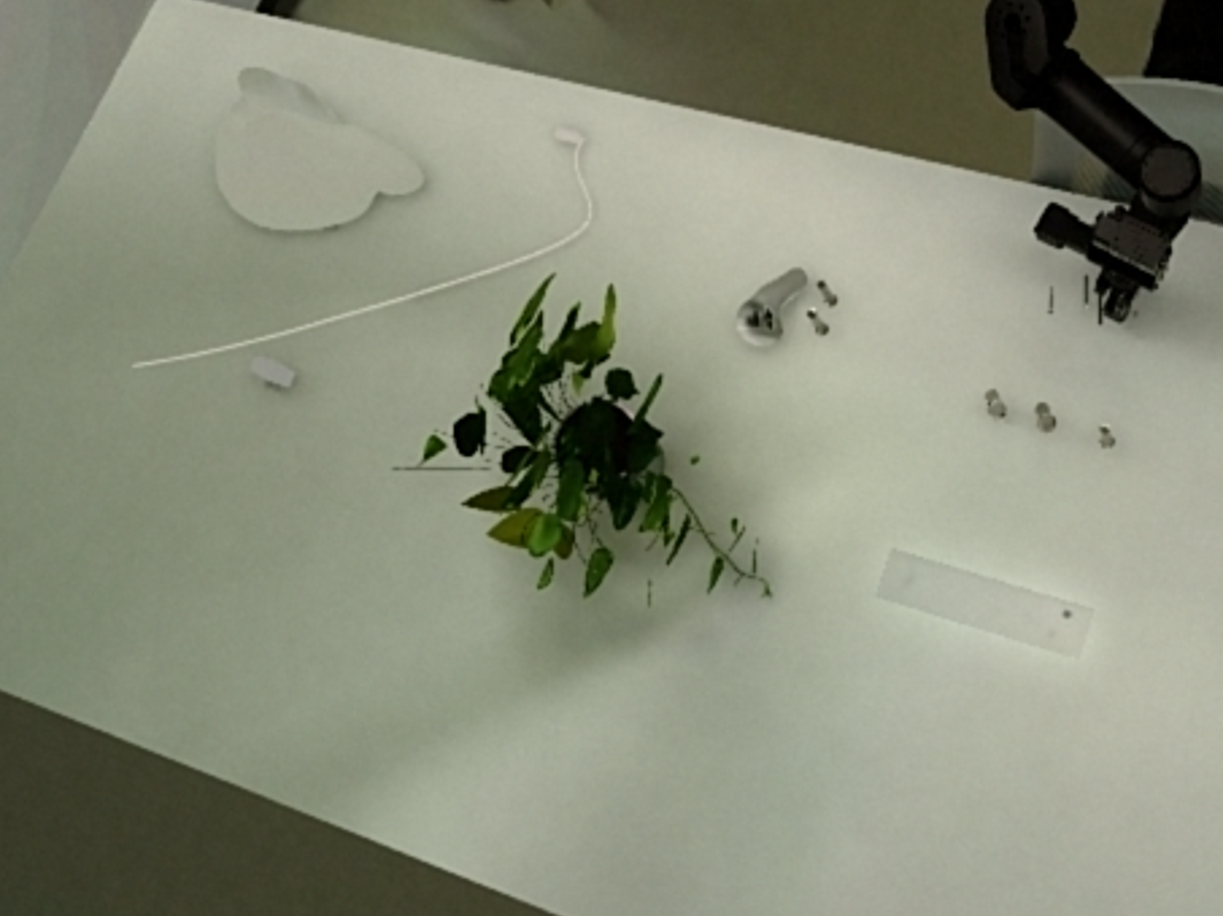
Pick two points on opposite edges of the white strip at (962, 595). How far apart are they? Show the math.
Actual span ~ 29.2 cm
Edges: (882, 571), (1087, 634)
Apparent span = sqrt((1087 - 882)**2 + (634 - 571)**2) = 214 px
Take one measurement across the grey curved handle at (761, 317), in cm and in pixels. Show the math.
Actual span ~ 11.3 cm
Edges: (749, 342), (784, 273)
Apparent span = sqrt((784 - 749)**2 + (342 - 273)**2) = 77 px
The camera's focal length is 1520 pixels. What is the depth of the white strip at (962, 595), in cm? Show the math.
Distance = focal length * actual span / apparent span = 1520 * 29.2 / 214 = 207.4 cm
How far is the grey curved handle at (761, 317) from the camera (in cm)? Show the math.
Distance = focal length * actual span / apparent span = 1520 * 11.3 / 77 = 223.1 cm
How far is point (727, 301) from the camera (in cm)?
225.4
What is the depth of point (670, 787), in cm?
209.8
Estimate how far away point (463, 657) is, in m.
2.211
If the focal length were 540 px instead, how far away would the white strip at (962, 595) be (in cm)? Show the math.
Distance = focal length * actual span / apparent span = 540 * 29.2 / 214 = 73.7 cm
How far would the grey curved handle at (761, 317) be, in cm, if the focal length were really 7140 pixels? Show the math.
Distance = focal length * actual span / apparent span = 7140 * 11.3 / 77 = 1047.8 cm
